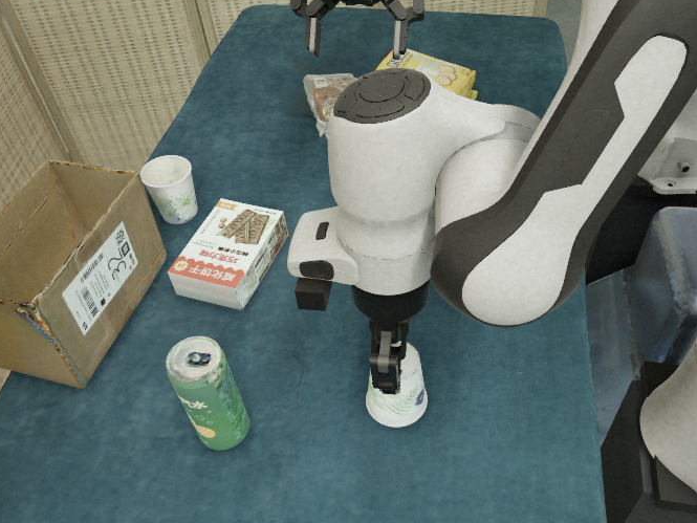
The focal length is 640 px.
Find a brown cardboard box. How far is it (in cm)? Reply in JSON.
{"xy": [86, 274], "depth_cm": 74.0}
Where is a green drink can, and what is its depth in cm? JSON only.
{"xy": [194, 386], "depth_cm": 61.3}
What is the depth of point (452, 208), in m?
0.434
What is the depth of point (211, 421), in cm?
66.2
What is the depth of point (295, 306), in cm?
85.4
